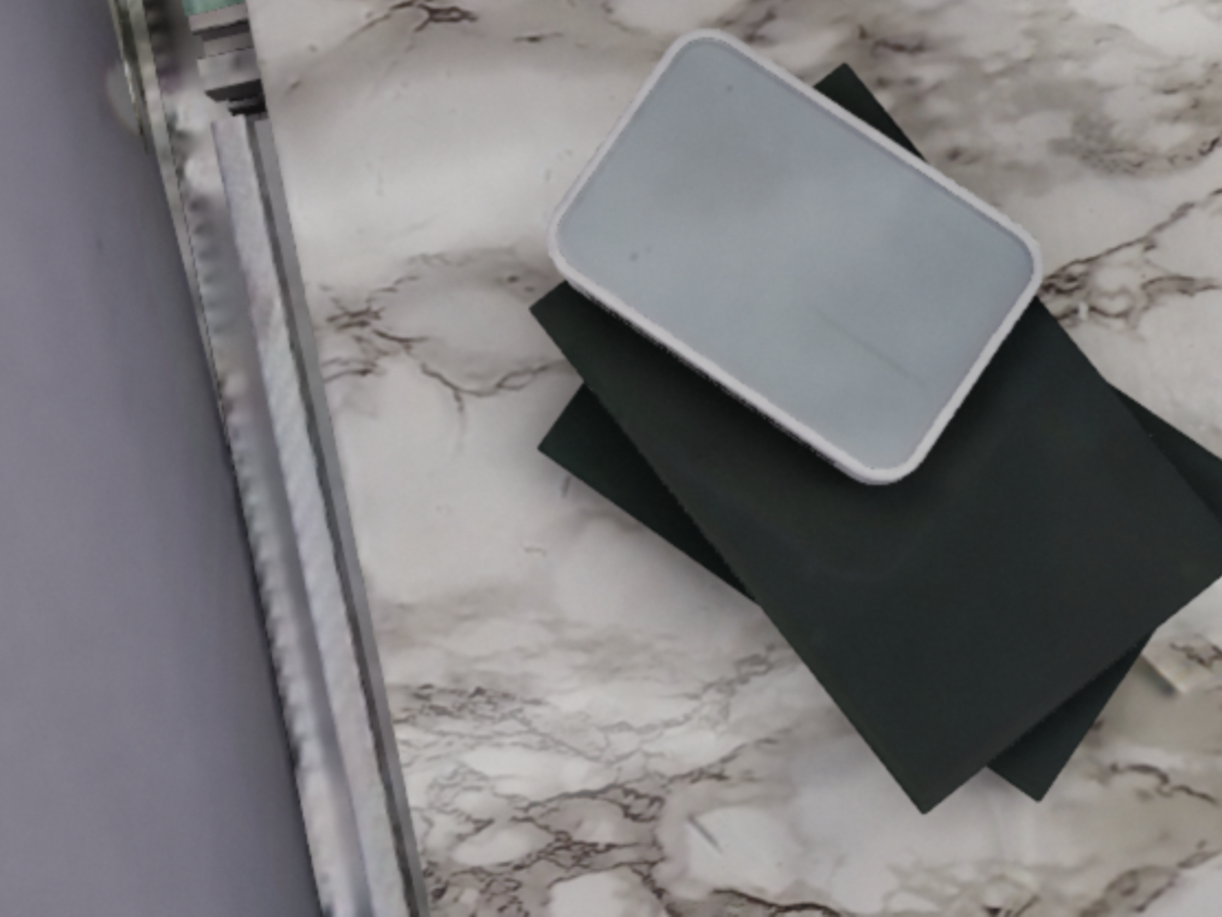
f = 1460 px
The small network switch located at (751,242) is roughly 70 mm across.
Measured end to end, the small network switch located at (751,242) is approximately 103 mm.
From where the picture was taken, the small network switch located at (751,242) is about 340 mm away.
